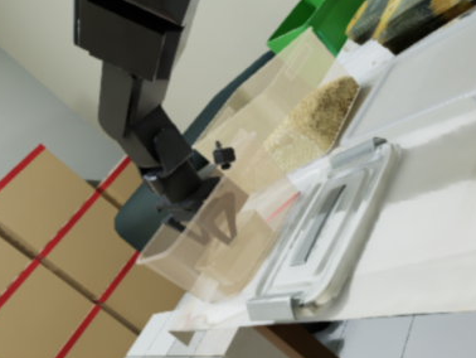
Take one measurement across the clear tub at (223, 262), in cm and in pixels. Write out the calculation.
True span: about 22.8 cm
Opposite edges: (179, 287), (276, 162)
Apparent span = sqrt((276 - 179)^2 + (287 - 162)^2) = 158 px
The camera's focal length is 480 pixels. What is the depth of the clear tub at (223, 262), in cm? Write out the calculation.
Depth = focal length * true span / apparent span = 480 * 22.8 / 158 = 69.3 cm
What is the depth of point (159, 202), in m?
0.718
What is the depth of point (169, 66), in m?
0.511
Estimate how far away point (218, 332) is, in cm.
159.6
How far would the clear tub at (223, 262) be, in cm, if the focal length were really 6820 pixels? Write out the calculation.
Depth = focal length * true span / apparent span = 6820 * 22.8 / 158 = 984.2 cm
